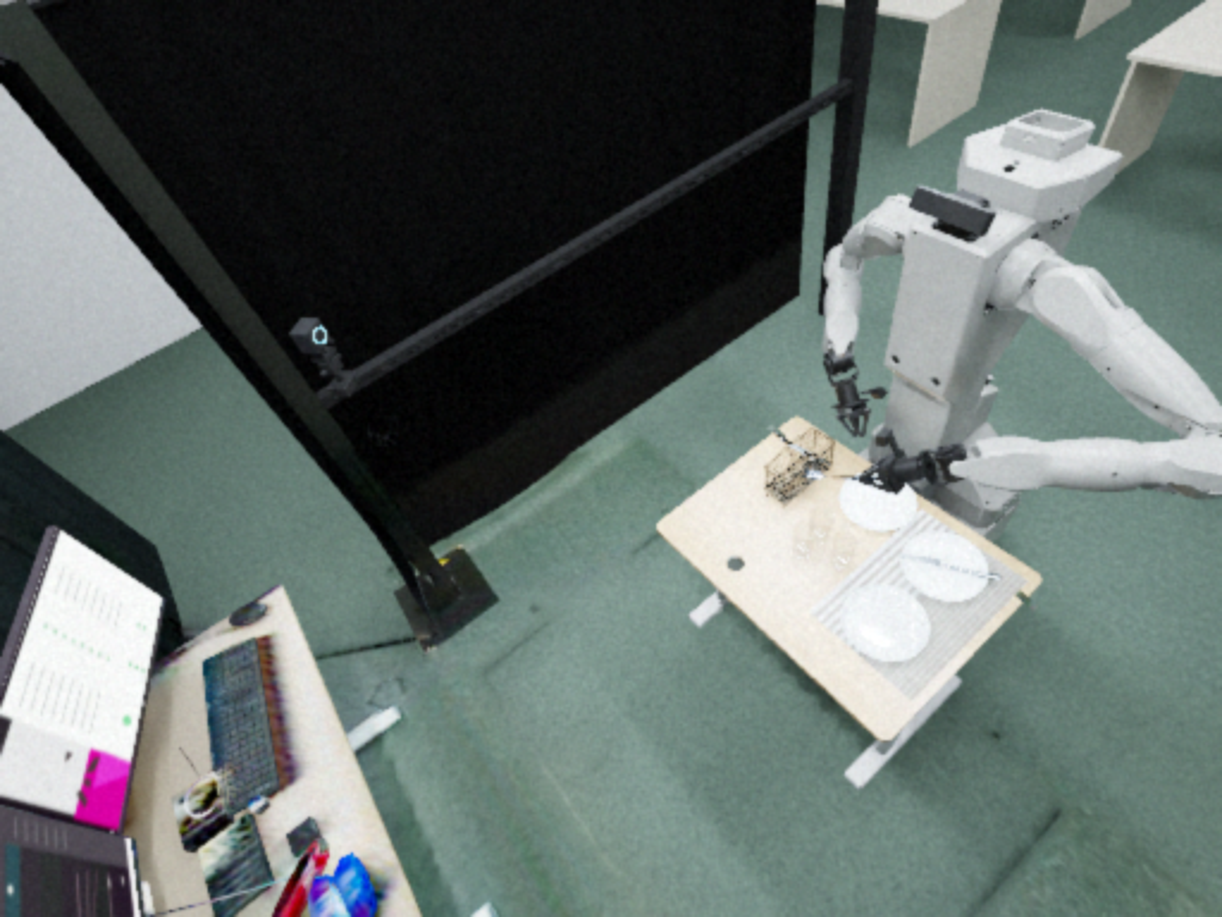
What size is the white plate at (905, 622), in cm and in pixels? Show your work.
Real size ≈ 19.8 cm
Edges: (843, 623), (928, 623)
Apparent size = 928 − 843 = 85 px
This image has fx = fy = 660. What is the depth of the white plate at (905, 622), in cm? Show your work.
Depth = focal length × real size ÷ apparent size = 660 × 19.8 ÷ 85 = 153.7 cm
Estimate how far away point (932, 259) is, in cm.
145.3
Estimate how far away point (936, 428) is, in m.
1.82
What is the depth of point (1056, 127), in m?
1.43
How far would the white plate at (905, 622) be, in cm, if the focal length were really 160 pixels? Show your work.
Depth = focal length × real size ÷ apparent size = 160 × 19.8 ÷ 85 = 37.3 cm
